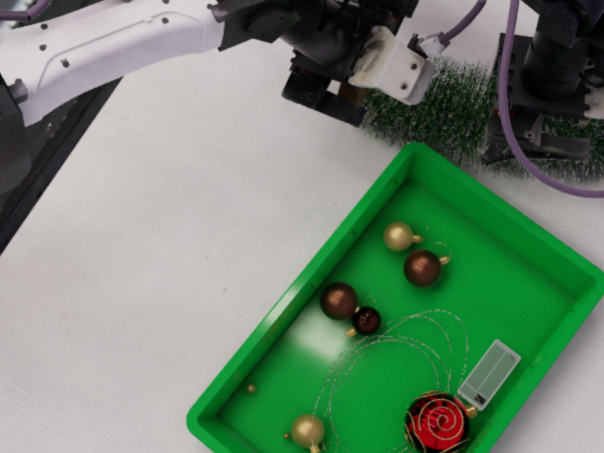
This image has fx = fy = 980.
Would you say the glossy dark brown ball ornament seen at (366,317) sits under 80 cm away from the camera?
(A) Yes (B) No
B
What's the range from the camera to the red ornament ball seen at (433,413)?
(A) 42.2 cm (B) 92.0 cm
B
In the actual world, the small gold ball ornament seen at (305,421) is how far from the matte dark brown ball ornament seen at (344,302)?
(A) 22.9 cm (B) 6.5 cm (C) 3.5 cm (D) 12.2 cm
D
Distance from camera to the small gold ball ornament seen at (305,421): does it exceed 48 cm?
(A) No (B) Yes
B
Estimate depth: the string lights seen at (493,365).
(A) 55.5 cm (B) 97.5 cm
B
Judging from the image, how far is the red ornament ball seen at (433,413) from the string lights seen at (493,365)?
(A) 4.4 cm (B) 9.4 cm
B
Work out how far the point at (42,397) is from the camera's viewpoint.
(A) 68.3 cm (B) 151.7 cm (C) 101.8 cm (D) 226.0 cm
C
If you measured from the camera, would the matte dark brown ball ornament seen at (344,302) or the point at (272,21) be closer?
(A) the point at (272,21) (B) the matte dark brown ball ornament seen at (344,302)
A
